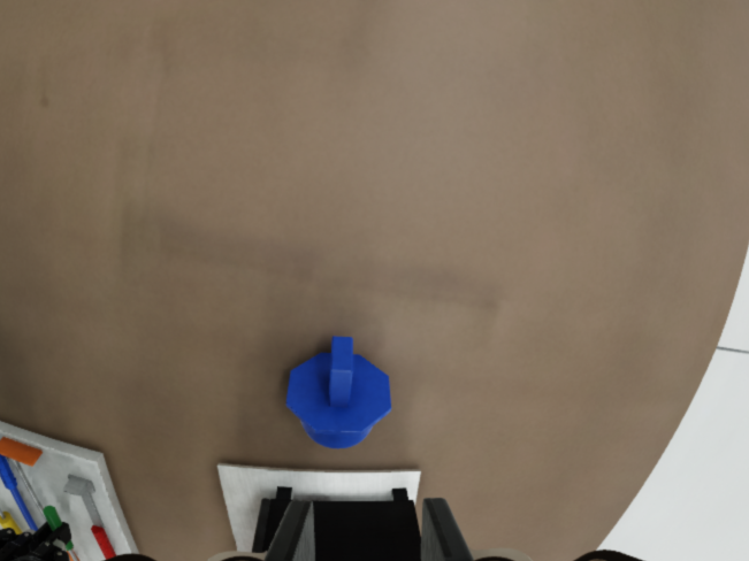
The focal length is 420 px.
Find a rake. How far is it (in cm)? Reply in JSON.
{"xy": [21, 450], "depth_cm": 27.3}
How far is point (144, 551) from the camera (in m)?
0.33
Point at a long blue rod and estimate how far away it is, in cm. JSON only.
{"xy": [4, 465], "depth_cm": 27.7}
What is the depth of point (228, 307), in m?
0.26
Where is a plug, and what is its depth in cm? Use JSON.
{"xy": [361, 393], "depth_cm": 24.3}
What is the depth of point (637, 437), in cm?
31.7
